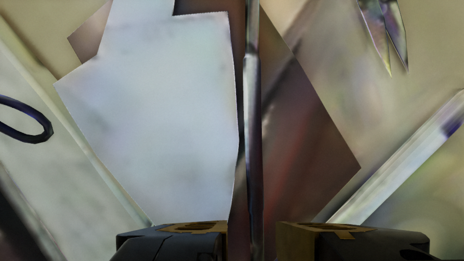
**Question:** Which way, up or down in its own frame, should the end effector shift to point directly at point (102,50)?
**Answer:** up

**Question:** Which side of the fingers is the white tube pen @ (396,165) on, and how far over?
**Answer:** 3.5 in right

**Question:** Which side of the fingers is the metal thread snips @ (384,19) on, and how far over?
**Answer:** 3.0 in right

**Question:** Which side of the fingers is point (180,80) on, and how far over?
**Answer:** 1.5 in left

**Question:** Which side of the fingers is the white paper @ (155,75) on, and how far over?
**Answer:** 2.0 in left

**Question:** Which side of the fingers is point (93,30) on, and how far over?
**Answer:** 3.5 in left

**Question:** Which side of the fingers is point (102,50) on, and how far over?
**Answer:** 3.1 in left

